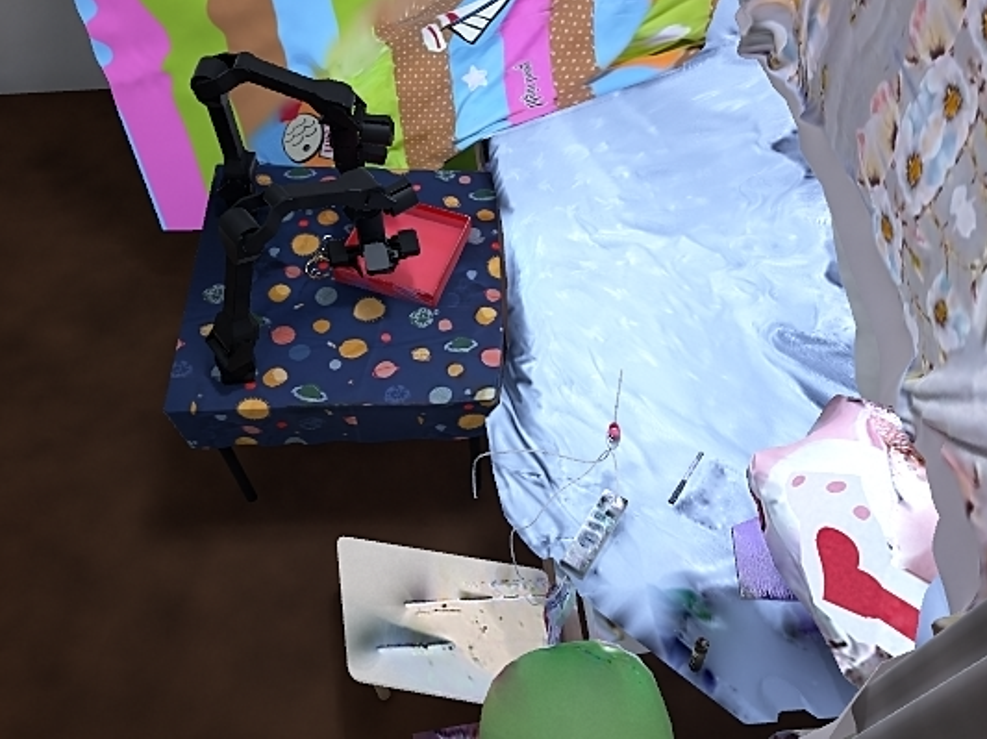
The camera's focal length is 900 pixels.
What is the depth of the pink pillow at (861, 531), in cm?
162.0
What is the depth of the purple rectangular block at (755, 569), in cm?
166.8
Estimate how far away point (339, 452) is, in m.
2.351
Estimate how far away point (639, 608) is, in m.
1.640
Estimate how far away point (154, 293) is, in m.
2.575
